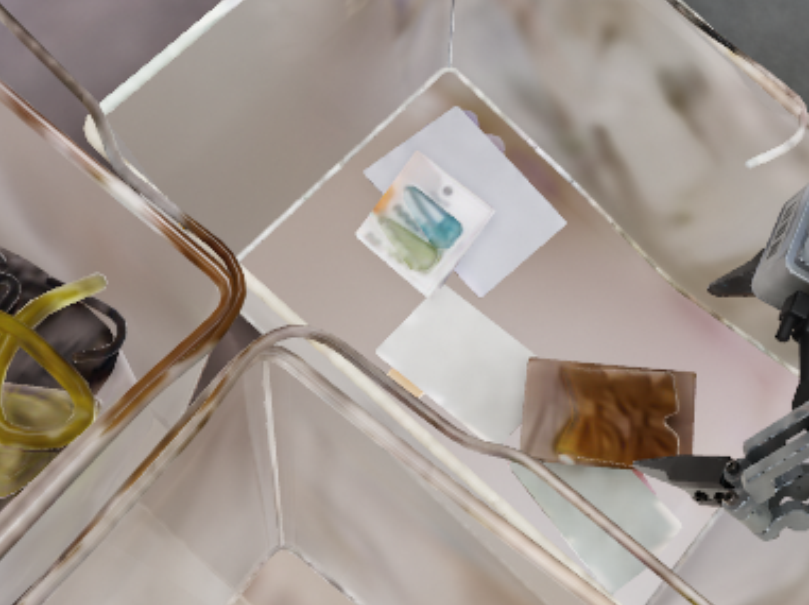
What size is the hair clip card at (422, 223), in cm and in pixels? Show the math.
Physical size ~ 6.0 cm
Edges: (384, 195), (464, 255)
Apparent size = sqrt((464 - 384)**2 + (255 - 195)**2) = 100 px
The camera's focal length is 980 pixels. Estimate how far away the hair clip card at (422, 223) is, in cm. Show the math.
Distance = focal length * physical size / apparent size = 980 * 6.0 / 100 = 58.8 cm
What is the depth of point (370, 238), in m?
0.57
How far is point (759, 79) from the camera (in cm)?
46.0
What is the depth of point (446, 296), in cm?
57.0
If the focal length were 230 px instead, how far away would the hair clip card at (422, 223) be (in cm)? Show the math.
Distance = focal length * physical size / apparent size = 230 * 6.0 / 100 = 13.8 cm
